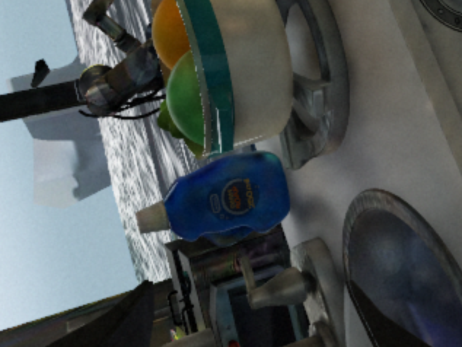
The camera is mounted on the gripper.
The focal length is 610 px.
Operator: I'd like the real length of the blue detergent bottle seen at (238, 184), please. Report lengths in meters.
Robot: 0.102 m
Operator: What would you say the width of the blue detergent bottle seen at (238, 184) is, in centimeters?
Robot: 7.1 cm
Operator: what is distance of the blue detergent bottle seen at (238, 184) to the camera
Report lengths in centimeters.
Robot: 50.1 cm
